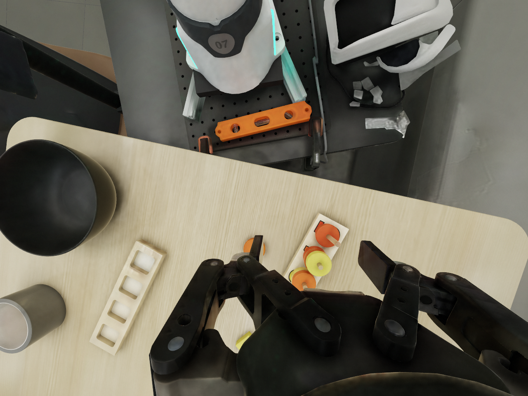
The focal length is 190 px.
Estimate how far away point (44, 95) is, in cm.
47.3
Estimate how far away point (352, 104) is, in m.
0.376
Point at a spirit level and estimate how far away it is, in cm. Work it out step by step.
Position in the image: (295, 109)
Edges: (215, 133), (311, 109)
Size in pixels = sqrt((311 - 215)**2 + (133 - 109)**2) = 99 px
Real size ~ 20.0 cm
Distance from the camera = focal length * real size / size in pixels = 190 * 20.0 / 99 = 38.4 cm
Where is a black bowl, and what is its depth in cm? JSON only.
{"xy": [71, 210], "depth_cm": 33.4}
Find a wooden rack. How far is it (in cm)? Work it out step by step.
Position in the image: (135, 272)
Edges: (112, 290), (142, 304)
Size in pixels = sqrt((142 - 112)**2 + (304 - 290)**2) = 33 px
Real size ~ 5.6 cm
Distance from the camera = focal length * real size / size in pixels = 190 * 5.6 / 33 = 32.2 cm
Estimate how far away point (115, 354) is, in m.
0.353
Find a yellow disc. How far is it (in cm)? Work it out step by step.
Position in the image: (314, 257)
Edges: (305, 263), (331, 263)
Size in pixels = 331 - 305 = 26 px
Real size ~ 3.7 cm
Distance from the camera = focal length * real size / size in pixels = 190 * 3.7 / 26 = 27.0 cm
